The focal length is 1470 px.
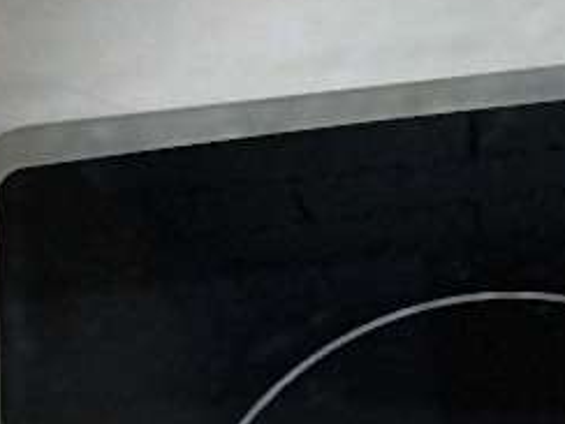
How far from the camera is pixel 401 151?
24.2 cm

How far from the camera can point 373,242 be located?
9.35 inches

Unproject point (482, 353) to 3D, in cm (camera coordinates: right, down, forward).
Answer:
(3.1, 2.2, 22.9)

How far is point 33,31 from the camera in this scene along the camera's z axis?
0.861 feet

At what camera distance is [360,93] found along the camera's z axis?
246 millimetres

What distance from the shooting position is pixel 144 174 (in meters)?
0.247

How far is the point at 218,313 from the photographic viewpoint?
237mm

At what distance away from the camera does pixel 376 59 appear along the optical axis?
25.2 centimetres

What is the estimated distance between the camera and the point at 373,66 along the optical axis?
0.825 feet

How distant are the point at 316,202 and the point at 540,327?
1.65 inches

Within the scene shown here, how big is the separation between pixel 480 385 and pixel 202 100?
0.069 meters

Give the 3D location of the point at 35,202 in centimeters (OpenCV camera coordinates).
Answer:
(-4.0, -0.1, 24.8)

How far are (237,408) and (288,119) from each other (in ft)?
0.160

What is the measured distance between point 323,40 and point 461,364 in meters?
0.063

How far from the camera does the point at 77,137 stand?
0.820ft

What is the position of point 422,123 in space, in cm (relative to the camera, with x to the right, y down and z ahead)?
(2.3, -1.5, 24.3)

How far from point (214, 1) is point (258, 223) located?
4.3 cm
